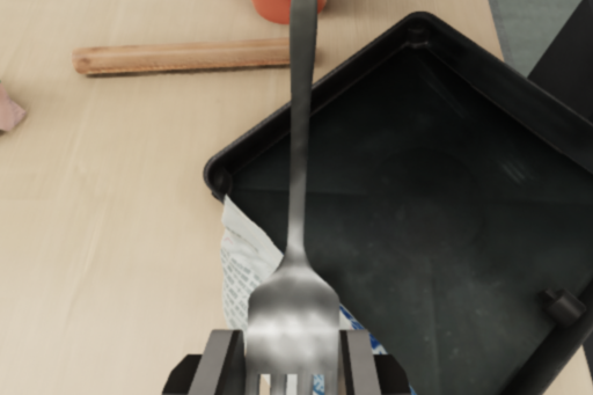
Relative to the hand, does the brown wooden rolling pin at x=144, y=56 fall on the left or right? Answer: left
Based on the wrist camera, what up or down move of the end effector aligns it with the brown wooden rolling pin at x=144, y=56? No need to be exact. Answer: 6 centimeters up
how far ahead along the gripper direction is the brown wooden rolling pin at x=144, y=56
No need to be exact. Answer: 34 centimeters
